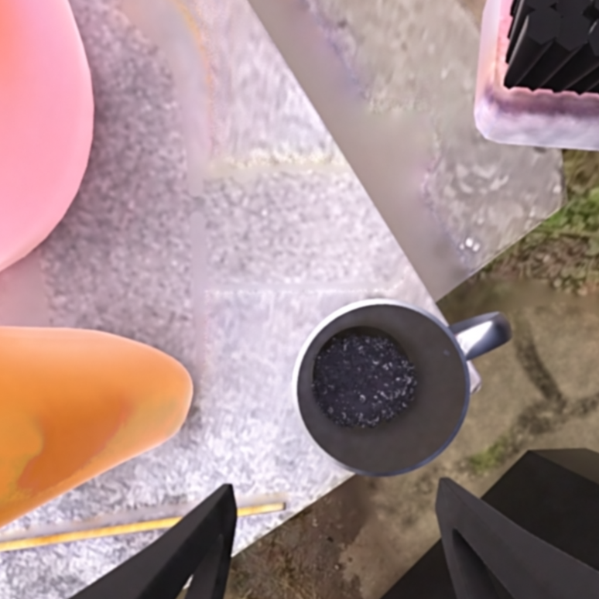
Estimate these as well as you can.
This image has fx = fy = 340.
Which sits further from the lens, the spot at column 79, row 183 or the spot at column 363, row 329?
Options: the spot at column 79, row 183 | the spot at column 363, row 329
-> the spot at column 79, row 183
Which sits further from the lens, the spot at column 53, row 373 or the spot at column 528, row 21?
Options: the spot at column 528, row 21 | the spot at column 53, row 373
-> the spot at column 53, row 373
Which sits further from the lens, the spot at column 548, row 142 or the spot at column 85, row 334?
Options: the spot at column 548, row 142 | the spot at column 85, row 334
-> the spot at column 85, row 334
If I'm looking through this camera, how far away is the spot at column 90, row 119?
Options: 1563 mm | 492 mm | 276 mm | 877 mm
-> 276 mm
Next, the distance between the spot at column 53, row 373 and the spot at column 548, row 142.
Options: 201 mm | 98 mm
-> 201 mm
